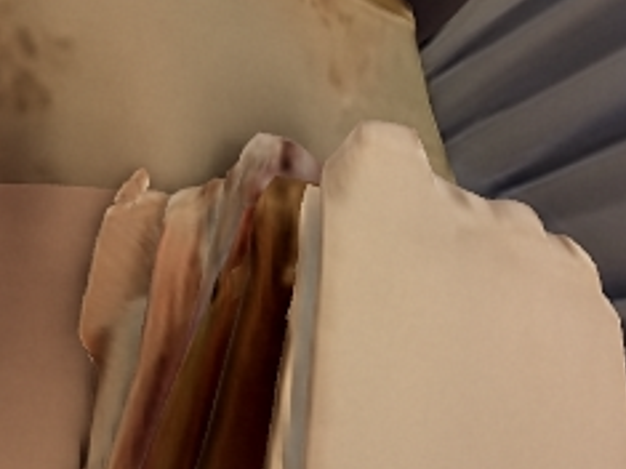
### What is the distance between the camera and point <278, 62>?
Approximately 37.1 centimeters.

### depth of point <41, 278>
The camera is 22.7 centimeters from point <41, 278>.

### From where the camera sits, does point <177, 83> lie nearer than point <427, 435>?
no

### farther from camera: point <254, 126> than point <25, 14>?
yes

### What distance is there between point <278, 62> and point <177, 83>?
Roughly 10.9 centimeters in a straight line.

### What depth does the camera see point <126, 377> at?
22.1 centimeters, roughly.

